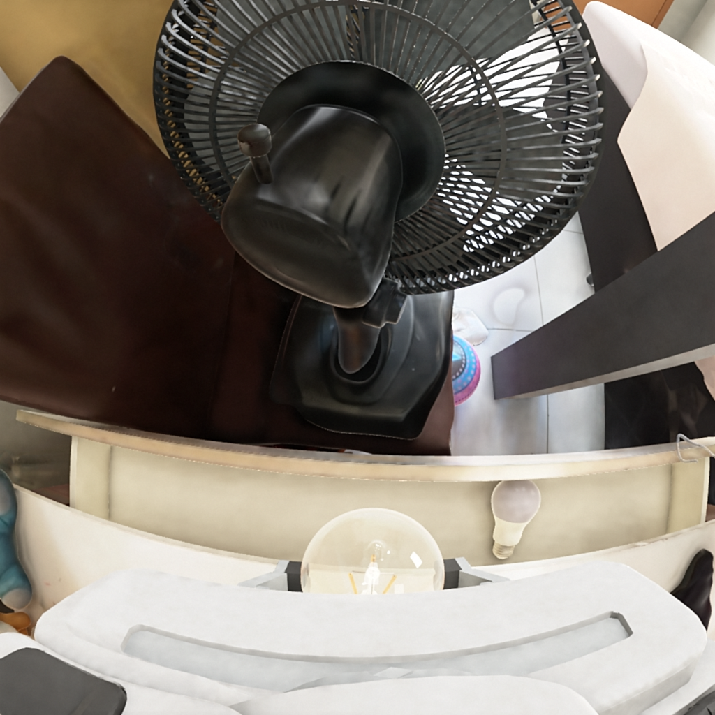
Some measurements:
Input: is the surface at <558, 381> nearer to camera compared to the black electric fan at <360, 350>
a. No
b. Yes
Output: a. No
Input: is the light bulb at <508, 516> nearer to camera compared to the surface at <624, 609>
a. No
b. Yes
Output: a. No
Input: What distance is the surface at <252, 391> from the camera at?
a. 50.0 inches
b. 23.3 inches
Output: b. 23.3 inches
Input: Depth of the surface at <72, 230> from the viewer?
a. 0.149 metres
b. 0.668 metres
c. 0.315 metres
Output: c. 0.315 metres
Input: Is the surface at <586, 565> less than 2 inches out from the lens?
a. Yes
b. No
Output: b. No
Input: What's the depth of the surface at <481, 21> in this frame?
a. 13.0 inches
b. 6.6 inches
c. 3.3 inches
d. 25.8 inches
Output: b. 6.6 inches
